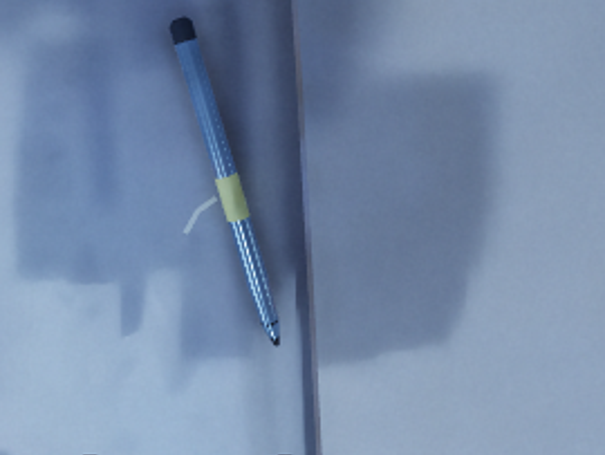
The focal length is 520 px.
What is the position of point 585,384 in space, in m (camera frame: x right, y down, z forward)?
(0.087, 0.046, 0.220)

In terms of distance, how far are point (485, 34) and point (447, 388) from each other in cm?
11.3

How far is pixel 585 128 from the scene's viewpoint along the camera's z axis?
0.638 feet

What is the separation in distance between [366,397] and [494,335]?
0.046m

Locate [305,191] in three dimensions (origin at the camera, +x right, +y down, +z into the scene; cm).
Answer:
(-0.1, -1.3, 16.9)

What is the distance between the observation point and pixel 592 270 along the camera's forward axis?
0.209m

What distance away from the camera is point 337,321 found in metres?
0.181

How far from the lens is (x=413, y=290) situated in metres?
0.188

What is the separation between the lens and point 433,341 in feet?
0.641

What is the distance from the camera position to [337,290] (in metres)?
0.179

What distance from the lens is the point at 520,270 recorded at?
200 mm

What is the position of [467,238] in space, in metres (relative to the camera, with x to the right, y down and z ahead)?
(0.048, 0.000, 0.190)

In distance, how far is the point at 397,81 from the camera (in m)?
0.168

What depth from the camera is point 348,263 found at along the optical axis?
0.178 m
